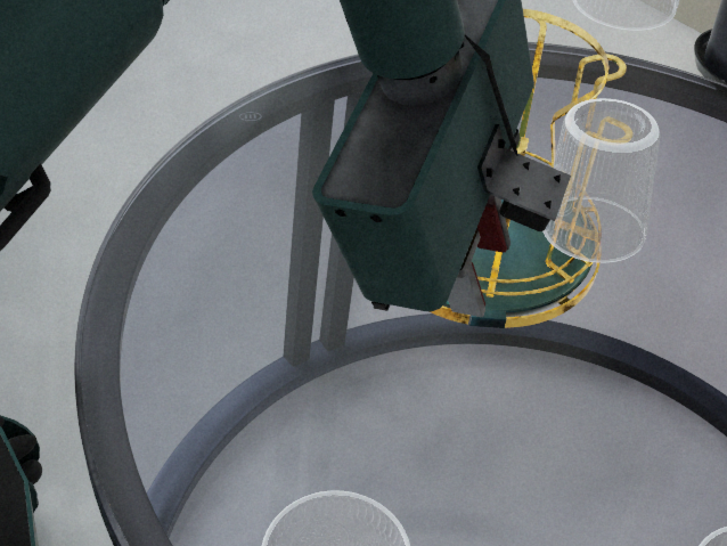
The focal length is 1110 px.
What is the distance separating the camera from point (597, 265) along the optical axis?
0.895 m

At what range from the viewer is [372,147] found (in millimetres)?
468

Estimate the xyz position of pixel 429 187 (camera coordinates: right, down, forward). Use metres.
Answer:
(0.027, -0.035, 0.456)

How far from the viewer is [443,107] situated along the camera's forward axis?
0.471 meters

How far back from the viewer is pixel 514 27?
1.707ft

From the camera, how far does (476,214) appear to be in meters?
0.518

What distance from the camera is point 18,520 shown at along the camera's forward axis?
902 millimetres

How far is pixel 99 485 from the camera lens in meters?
0.725

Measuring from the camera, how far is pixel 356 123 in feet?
1.571

